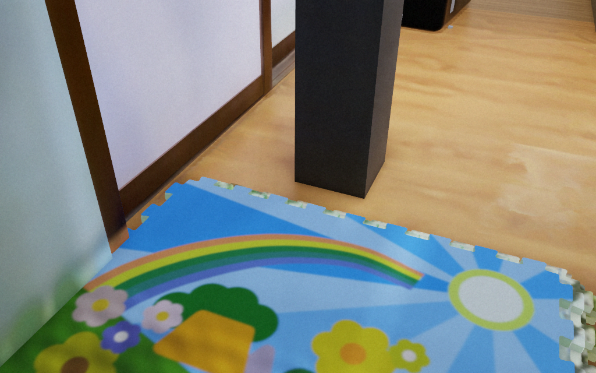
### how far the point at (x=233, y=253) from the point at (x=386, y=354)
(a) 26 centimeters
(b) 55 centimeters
a

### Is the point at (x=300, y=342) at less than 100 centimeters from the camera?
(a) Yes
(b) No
a

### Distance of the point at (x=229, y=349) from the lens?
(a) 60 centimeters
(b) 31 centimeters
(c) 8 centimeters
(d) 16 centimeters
a

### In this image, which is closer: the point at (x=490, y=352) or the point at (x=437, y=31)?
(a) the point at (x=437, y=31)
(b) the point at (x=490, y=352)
b

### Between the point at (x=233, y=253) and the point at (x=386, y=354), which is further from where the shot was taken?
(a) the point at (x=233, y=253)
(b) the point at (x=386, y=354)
a

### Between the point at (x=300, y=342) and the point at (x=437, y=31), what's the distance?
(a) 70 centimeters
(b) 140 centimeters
b

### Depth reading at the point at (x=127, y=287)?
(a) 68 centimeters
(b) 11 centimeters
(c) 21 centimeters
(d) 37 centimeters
a

